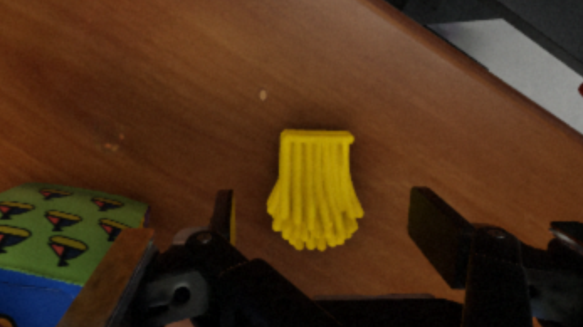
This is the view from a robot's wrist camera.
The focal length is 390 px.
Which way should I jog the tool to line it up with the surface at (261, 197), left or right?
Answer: Easy: left.
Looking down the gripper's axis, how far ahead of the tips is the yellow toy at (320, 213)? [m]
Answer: That'd be 0.032 m.
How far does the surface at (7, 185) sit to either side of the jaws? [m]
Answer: My estimate is 0.171 m to the left.
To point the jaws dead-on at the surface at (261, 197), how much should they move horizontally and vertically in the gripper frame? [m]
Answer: It's 0.023 m to the left and 0.023 m down.
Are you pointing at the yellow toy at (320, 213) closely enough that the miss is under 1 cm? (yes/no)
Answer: No.
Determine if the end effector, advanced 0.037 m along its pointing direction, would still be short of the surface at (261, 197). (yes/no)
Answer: Yes.
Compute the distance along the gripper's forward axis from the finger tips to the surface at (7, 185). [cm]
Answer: Looks like 5.5 cm.
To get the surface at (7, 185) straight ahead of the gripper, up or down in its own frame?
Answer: In the gripper frame, pointing straight at the surface at (7, 185) requires the gripper to move down.
